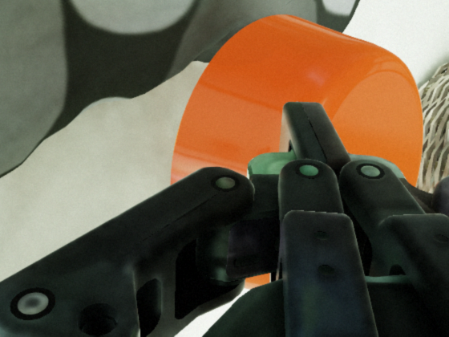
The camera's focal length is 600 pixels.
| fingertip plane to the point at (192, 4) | 6.4 centimetres. |
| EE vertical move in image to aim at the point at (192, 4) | Up. |
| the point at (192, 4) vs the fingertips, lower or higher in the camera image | Higher. |
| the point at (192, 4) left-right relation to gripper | Left. |
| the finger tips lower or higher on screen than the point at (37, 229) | Higher. |
